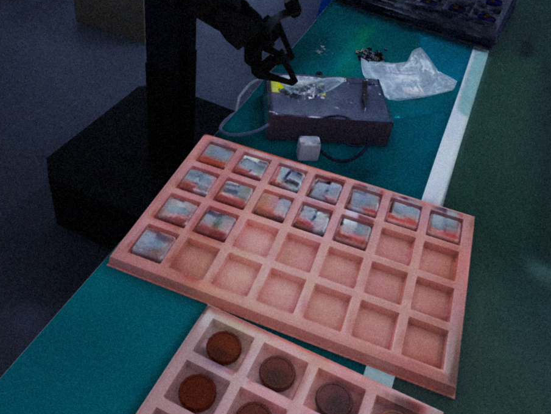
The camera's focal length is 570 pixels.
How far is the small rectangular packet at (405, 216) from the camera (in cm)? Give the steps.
True span ≈ 5.0 cm
Opposite edges: (387, 211), (418, 220)
Span in the image = sqrt((418 - 387)^2 + (220 - 211)^2) = 32 px
Depth = focal length * true span / span in the image = 570 * 5.0 / 32 = 89.1 cm
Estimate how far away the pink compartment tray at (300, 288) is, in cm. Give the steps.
True span ≈ 49.1 cm
Opposite edges: (160, 191), (465, 308)
Span in the image = sqrt((465 - 160)^2 + (308 - 191)^2) = 327 px
Depth = focal length * true span / span in the image = 570 * 49.1 / 327 = 85.6 cm
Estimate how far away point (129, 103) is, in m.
2.027
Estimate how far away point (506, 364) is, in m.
0.764
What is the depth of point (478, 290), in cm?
85.7
